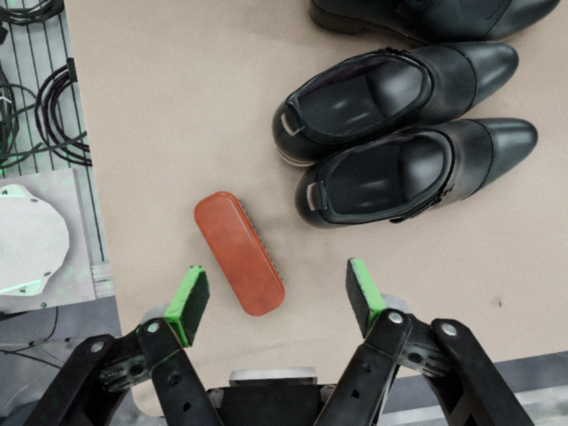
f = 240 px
<question>Please work out how wide the shoe brush near (x=254, y=265) is.</question>
<answer>50 mm.</answer>
<question>How long is the shoe brush near (x=254, y=265) in reality?</question>
<answer>137 mm.</answer>
<question>how far away is the shoe brush near (x=254, y=265) from the camera in this shot</question>
<answer>248 mm.</answer>
